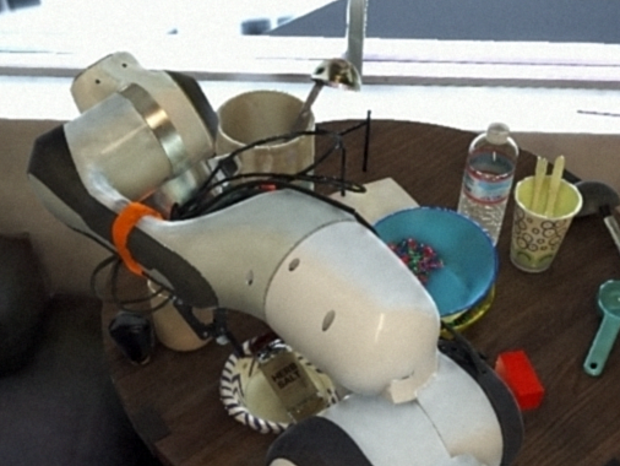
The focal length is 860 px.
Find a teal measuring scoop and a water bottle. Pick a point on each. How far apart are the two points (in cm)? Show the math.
Teal measuring scoop: at (613, 303), depth: about 114.6 cm
Water bottle: at (487, 174), depth: about 110.4 cm
Gap across the image: about 24.2 cm
Depth gap = 114.6 - 110.4 = 4.2 cm
Distance = sqrt(gap across the image^2 + depth gap^2) = sqrt(24.2^2 + 4.2^2) = 24.6 cm
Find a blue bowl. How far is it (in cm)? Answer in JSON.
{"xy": [446, 237], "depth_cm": 113.0}
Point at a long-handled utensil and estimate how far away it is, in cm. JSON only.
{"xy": [599, 200], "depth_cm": 119.5}
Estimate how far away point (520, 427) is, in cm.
67.4
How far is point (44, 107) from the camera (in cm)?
176.8
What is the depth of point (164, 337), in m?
1.074
